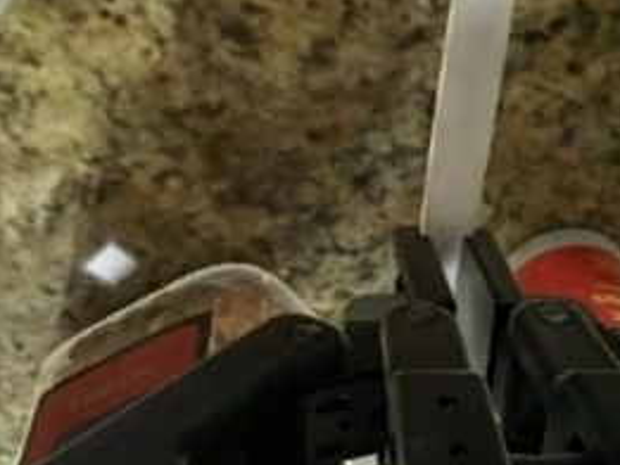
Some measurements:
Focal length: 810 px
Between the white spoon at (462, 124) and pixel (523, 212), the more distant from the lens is pixel (523, 212).
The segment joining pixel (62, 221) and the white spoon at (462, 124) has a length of 210 mm.
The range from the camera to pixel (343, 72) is 277 mm.
